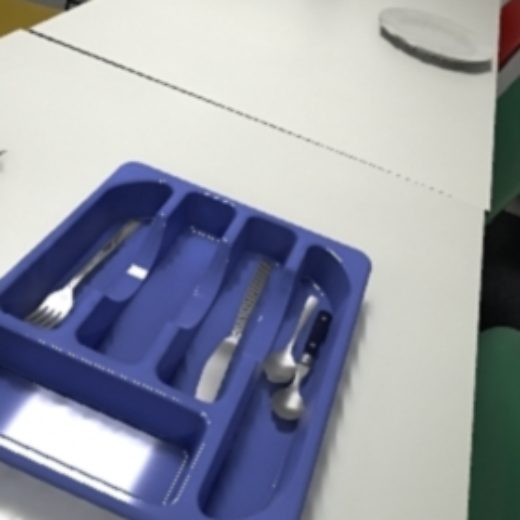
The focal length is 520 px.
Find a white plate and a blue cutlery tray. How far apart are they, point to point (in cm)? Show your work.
White plate: pixel (429, 30), depth ≈ 118.3 cm
Blue cutlery tray: pixel (108, 433), depth ≈ 39.5 cm
Gap across the image ≈ 94.7 cm
Depth gap = 118.3 - 39.5 = 78.8 cm
Total distance = sqrt(gap across the image^2 + depth gap^2) = sqrt(94.7^2 + 78.8^2) = 123.2 cm
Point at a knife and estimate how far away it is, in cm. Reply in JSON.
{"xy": [216, 372], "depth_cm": 44.7}
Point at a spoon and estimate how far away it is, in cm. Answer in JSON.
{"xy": [292, 400], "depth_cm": 44.6}
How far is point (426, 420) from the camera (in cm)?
46.6
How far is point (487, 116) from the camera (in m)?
0.951
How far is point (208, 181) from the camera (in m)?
0.637
